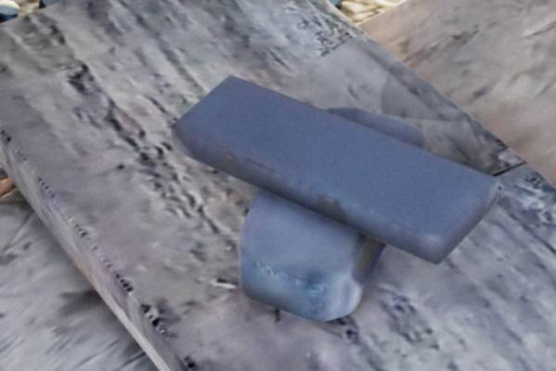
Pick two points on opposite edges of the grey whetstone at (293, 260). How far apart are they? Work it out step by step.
Actual size ~ 6.0 cm
Edge pixels: (239, 237), (363, 291)
Apparent size = sqrt((363 - 239)**2 + (291 - 237)**2) = 135 px
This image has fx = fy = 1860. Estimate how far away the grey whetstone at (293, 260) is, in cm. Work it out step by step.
Distance = focal length * actual size / apparent size = 1860 * 6.0 / 135 = 82.7 cm
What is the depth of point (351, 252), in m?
0.810
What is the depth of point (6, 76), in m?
0.961
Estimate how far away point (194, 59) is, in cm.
96.7
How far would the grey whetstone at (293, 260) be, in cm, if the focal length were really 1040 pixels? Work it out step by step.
Distance = focal length * actual size / apparent size = 1040 * 6.0 / 135 = 46.2 cm
